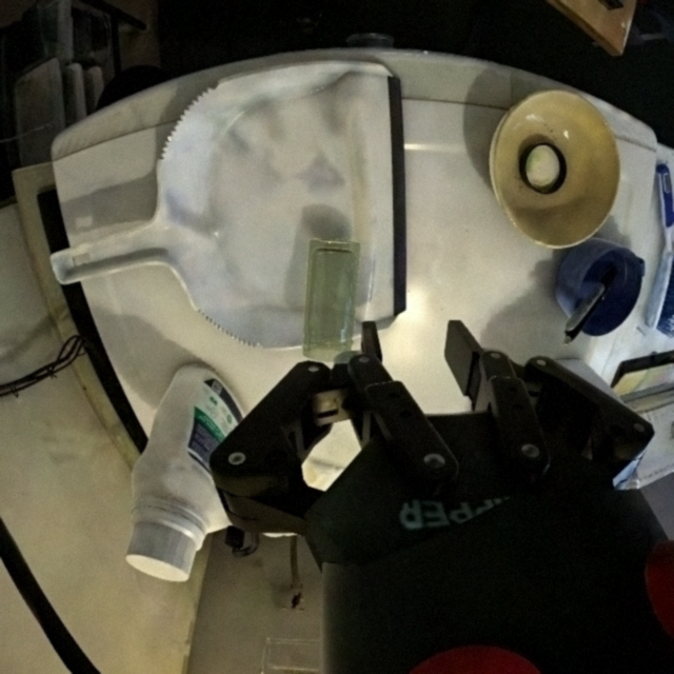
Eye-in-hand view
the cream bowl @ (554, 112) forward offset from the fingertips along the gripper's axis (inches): 5.5
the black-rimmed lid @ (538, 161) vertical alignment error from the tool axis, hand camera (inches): up 4.4
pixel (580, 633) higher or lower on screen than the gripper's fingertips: lower
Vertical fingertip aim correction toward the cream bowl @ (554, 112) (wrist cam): up
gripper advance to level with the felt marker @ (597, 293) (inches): 5.4
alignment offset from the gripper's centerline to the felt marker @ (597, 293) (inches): right 9.4, then down 0.5
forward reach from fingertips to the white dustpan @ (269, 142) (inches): 5.8
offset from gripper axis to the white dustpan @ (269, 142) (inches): left 3.8, then up 4.4
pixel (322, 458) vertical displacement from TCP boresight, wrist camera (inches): down 11.2
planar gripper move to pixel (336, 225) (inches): left 1.6, then up 1.4
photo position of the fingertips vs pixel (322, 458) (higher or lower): higher
